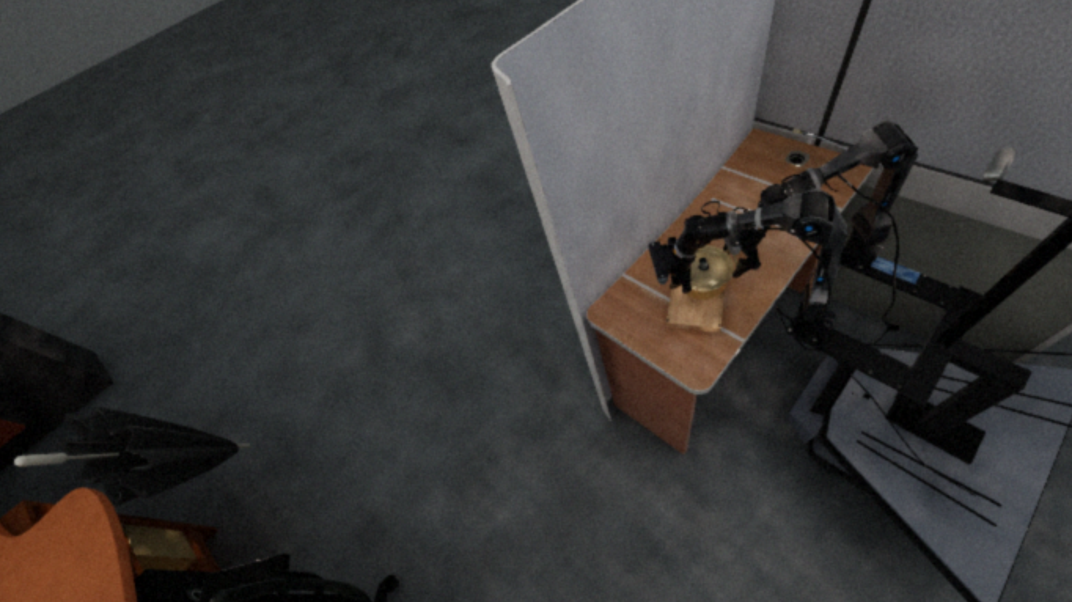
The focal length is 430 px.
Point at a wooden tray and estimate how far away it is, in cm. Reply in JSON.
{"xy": [709, 321], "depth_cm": 125.6}
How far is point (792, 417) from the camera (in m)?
1.63
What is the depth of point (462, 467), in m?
1.95
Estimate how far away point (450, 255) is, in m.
2.62
